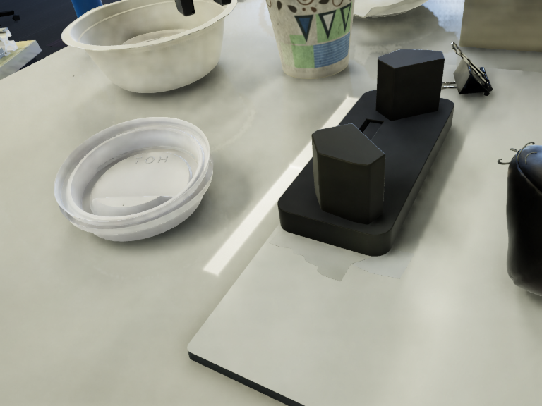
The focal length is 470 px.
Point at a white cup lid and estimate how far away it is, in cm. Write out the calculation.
Location: (113, 192)
Endpoints: (55, 197), (209, 146)
Apparent size = sqrt((209 - 55)**2 + (197 - 146)**2) = 162 px
True size ~ 9.4 cm
Depth = focal length * true size / apparent size = 470 * 9.4 / 162 = 27.3 cm
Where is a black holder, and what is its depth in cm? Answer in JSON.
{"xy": [387, 138], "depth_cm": 27.3}
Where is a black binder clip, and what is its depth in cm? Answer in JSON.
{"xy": [464, 78], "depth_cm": 32.6}
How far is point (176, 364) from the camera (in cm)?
19.8
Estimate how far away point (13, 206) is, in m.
0.30
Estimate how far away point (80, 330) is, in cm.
21.8
